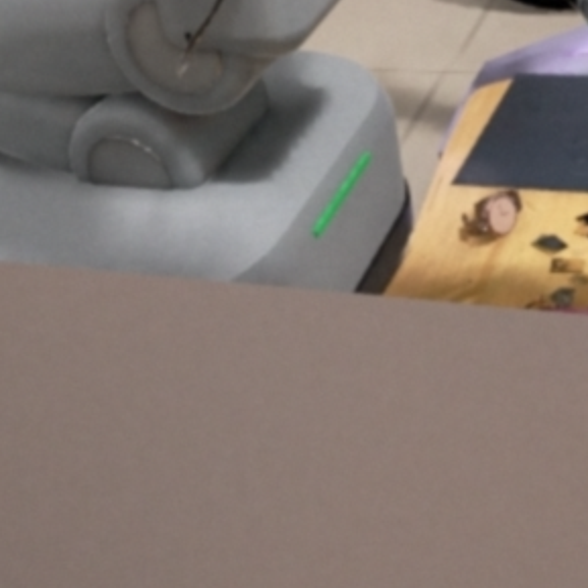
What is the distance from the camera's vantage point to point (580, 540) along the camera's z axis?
42.7cm

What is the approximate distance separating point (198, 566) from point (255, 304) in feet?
0.544

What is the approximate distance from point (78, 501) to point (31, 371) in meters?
0.100

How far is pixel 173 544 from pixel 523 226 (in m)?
0.667

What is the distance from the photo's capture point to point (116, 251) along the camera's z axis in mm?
1119

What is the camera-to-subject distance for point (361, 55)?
201.3 centimetres

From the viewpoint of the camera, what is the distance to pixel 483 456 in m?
0.470

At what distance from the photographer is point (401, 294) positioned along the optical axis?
1.008 m

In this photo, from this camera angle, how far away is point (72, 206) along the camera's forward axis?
3.924 feet

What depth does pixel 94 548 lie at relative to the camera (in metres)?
0.470

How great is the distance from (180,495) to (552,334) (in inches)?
7.08

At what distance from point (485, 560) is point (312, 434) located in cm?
10.2

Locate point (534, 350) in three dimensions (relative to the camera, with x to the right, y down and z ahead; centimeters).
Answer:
(10.7, 2.5, 51.7)

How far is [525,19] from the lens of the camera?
2021mm

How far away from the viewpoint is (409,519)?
451 millimetres

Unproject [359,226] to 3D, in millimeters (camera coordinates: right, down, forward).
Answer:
(72, -74, 1280)

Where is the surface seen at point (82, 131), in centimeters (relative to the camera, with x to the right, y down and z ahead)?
(-21.5, -16.6, 119.1)
